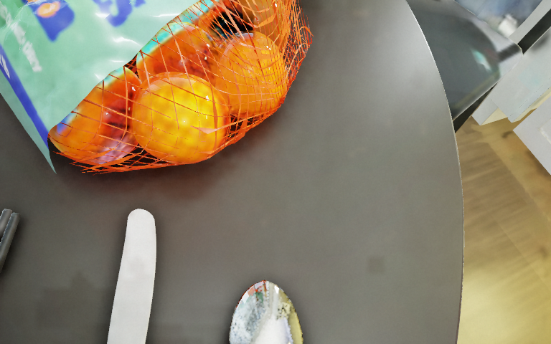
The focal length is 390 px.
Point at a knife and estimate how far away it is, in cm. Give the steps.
Position in the image: (137, 310)
Endpoints: (118, 275), (154, 281)
Apparent size = √((154 − 118)² + (281 − 275)²) = 36 px
True size ≈ 1.7 cm
Distance = focal length × true size / apparent size = 390 × 1.7 / 36 = 18.4 cm
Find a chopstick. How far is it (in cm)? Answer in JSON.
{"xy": [6, 241], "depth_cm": 18.5}
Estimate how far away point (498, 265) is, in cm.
112.2
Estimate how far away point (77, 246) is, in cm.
19.5
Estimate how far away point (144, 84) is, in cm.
20.1
